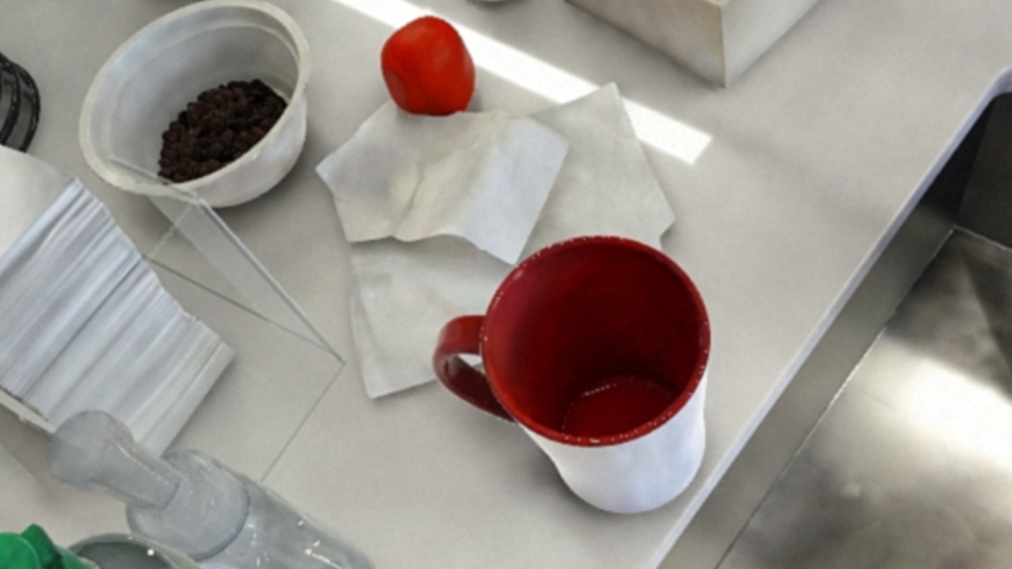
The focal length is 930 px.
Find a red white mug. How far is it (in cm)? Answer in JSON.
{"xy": [595, 391], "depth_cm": 46.3}
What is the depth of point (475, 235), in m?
0.477
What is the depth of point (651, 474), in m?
0.386
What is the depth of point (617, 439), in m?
0.335
